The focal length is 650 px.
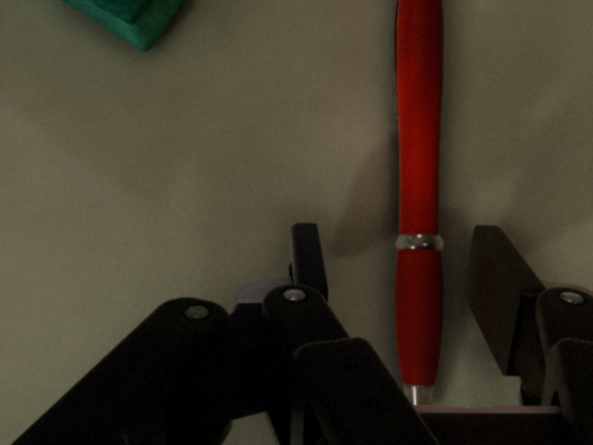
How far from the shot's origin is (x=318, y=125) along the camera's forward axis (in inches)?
7.38

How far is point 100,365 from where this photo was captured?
102 millimetres

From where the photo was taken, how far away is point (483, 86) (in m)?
0.189

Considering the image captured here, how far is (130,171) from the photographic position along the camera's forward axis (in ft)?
0.608

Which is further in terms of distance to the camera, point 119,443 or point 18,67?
point 18,67

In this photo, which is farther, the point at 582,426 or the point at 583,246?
the point at 583,246

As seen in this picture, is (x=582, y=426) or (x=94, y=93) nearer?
(x=582, y=426)

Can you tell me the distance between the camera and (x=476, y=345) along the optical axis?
0.595 ft

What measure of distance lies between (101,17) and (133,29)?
14 mm

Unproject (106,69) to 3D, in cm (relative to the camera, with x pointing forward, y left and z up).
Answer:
(18.8, 5.5, 4.4)

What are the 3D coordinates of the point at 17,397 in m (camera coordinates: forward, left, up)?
(0.179, 0.076, -0.048)

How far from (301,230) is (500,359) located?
54 millimetres

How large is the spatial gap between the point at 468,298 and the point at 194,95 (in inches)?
3.74

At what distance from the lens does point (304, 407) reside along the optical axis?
0.100m

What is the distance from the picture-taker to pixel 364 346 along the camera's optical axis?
0.101m

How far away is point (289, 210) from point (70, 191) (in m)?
0.062

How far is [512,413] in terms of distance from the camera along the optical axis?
3.92 inches

